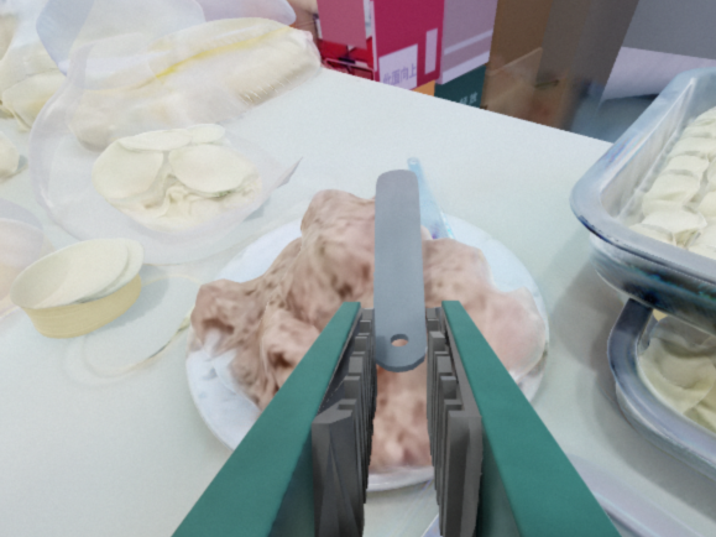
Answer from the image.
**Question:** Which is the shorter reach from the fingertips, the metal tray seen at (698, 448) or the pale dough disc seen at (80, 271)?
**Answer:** metal tray

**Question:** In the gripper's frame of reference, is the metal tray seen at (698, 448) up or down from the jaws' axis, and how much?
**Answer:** 6.2 cm down

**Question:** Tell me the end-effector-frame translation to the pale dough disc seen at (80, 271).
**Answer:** 22.3 cm left; 1.7 cm down; 15.1 cm forward

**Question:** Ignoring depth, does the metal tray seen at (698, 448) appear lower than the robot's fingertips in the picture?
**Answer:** yes

